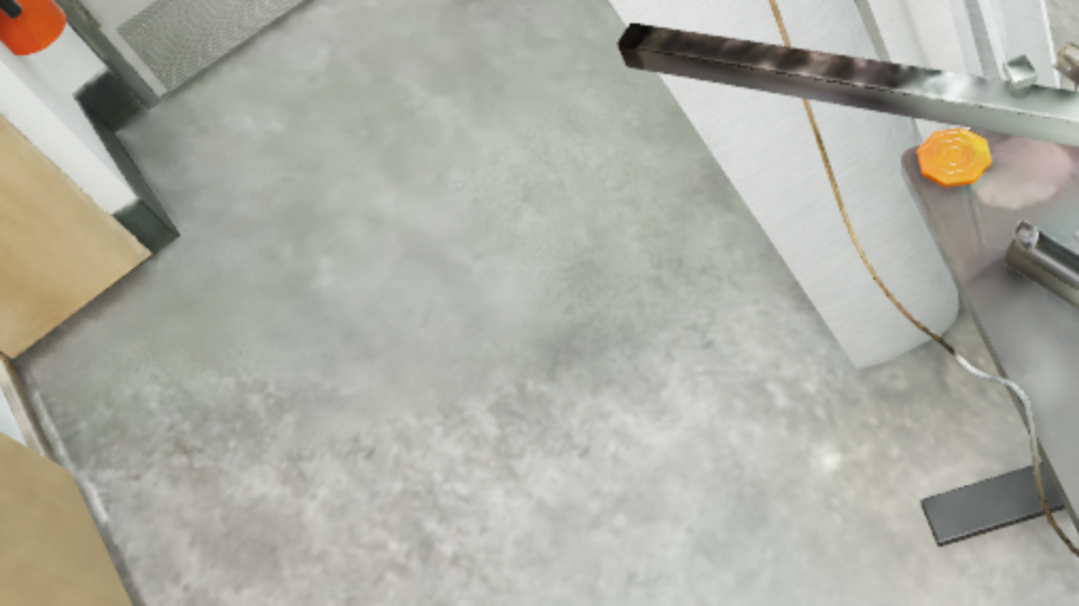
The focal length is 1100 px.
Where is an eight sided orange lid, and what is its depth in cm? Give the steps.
Position in the image: (952, 157)
Endpoints: (920, 163), (989, 151)
Apparent size = √((989 − 920)² + (163 − 151)²) = 70 px
Real size ≈ 6.3 cm
Distance = focal length × real size ÷ apparent size = 1100 × 6.3 ÷ 70 = 99.0 cm
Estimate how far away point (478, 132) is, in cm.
230.6
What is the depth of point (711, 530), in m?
1.749
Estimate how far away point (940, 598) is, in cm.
162.3
